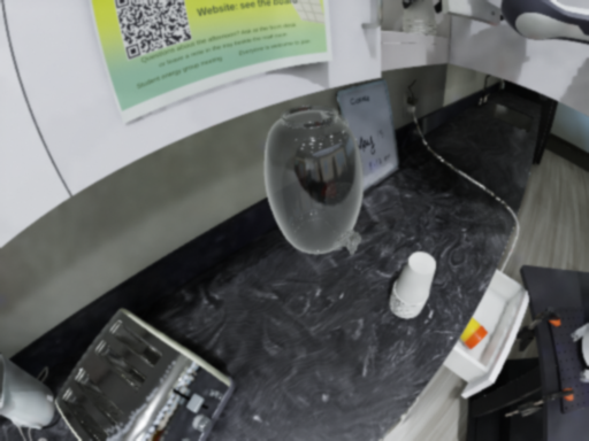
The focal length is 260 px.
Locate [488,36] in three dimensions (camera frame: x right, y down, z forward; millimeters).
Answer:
(442, -421, 379)

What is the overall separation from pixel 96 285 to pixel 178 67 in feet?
1.89

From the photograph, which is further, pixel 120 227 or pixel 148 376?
pixel 120 227

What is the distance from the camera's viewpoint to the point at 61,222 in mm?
390

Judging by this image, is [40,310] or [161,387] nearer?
[161,387]

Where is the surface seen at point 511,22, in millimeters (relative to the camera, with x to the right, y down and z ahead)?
(329, -301, 219)

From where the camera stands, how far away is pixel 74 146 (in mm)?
146

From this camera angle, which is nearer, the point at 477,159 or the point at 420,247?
the point at 420,247

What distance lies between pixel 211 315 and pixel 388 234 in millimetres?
523

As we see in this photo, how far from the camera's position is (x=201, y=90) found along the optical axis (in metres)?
0.19

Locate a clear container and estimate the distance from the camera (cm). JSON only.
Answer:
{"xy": [327, 191], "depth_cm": 51.9}

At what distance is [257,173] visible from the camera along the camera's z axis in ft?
2.25

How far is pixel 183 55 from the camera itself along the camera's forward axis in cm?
16.7

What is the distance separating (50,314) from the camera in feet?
1.38

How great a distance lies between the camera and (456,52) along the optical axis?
1.553 ft

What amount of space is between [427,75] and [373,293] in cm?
108.3

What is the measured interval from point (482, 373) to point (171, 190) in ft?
2.83

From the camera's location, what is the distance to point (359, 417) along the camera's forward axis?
0.38 m
